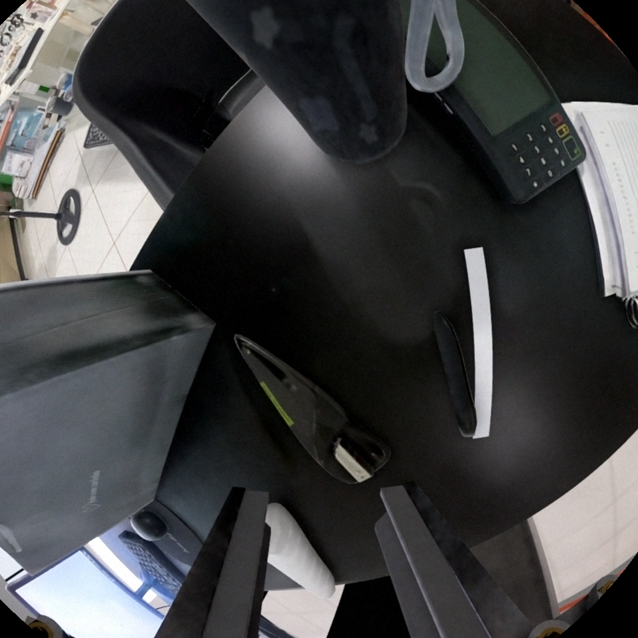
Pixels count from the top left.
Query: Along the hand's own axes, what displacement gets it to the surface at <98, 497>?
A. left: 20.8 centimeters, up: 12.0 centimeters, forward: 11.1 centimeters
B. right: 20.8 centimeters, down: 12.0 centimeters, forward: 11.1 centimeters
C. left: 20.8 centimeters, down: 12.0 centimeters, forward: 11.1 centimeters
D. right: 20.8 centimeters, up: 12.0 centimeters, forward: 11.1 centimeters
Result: C
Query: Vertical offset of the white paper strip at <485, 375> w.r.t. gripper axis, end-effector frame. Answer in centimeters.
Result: up: 2.0 centimeters
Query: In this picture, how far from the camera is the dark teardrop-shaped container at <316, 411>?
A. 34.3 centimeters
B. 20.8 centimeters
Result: B
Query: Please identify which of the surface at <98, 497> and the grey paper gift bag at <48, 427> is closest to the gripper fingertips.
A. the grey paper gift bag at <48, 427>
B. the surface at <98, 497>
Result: A
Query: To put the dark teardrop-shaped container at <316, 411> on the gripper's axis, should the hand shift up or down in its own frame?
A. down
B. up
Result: A
